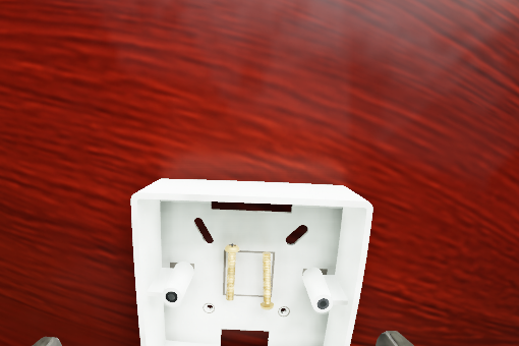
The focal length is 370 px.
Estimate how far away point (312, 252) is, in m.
0.166
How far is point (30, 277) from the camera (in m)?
0.188
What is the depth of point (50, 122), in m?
0.164
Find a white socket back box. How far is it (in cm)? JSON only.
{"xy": [330, 278], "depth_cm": 16.4}
